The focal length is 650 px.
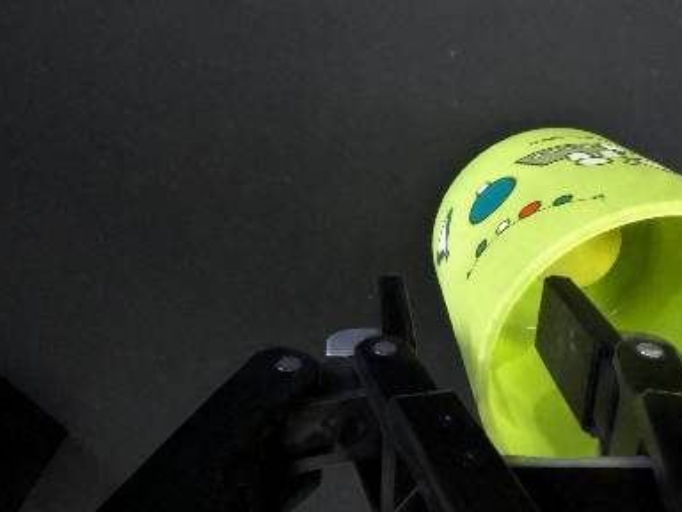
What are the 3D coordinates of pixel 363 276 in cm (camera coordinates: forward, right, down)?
(25.0, 0.8, 0.8)

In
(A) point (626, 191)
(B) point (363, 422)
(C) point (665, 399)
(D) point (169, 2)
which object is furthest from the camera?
(D) point (169, 2)

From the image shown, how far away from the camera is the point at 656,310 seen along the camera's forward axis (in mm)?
224

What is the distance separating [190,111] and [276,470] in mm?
145

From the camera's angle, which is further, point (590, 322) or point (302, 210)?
point (302, 210)

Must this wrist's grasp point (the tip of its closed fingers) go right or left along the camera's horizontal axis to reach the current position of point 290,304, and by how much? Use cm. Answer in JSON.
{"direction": "left", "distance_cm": 5.4}

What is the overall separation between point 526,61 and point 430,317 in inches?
3.96

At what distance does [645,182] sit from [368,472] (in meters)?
0.094

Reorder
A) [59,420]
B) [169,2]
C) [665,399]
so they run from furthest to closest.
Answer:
[59,420] > [169,2] > [665,399]

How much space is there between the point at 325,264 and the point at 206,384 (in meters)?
0.072

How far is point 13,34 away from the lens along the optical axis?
21.9cm

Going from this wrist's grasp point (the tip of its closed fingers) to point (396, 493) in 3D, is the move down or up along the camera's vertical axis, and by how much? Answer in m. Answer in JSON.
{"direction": "down", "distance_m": 0.024}

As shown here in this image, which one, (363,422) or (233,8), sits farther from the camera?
(233,8)

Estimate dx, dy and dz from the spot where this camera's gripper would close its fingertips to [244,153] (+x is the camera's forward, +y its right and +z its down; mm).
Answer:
(60, -68, -50)

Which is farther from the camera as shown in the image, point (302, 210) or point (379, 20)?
point (302, 210)

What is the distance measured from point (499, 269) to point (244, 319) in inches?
5.01

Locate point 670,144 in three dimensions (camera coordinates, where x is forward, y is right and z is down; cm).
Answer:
(23.0, 11.7, -3.9)

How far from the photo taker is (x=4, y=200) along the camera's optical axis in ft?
0.788

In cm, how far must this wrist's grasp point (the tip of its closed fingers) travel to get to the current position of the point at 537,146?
6.5

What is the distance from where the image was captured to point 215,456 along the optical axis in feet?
0.313

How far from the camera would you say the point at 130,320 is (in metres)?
0.257

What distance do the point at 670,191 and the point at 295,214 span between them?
13.1 cm

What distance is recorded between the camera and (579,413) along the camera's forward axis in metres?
0.143

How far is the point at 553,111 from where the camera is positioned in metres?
0.226

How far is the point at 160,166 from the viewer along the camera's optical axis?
235 millimetres

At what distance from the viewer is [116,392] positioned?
0.883ft

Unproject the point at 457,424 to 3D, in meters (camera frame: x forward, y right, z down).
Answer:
(0.096, 0.017, 0.025)
